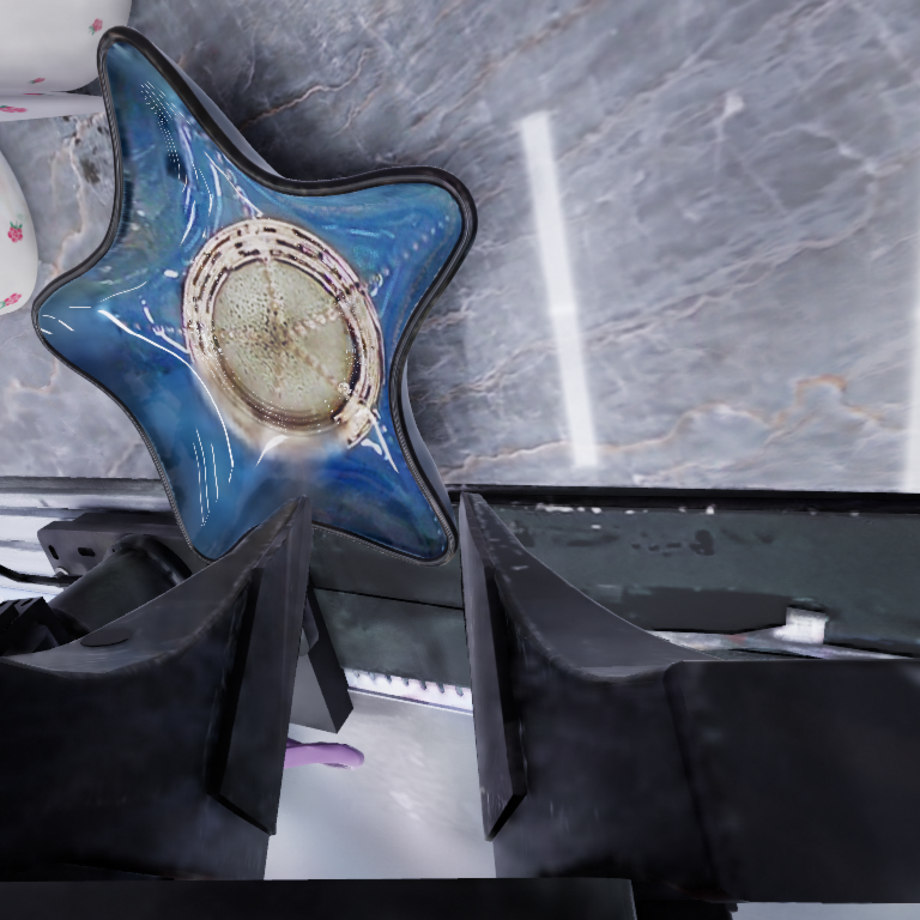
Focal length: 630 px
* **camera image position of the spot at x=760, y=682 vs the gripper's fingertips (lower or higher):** lower
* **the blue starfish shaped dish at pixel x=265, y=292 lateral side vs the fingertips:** left
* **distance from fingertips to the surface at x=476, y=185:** 128 millimeters
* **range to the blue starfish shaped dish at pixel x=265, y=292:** 267 millimeters
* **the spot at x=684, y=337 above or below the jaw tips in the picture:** above
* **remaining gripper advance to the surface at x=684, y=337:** 77 millimeters
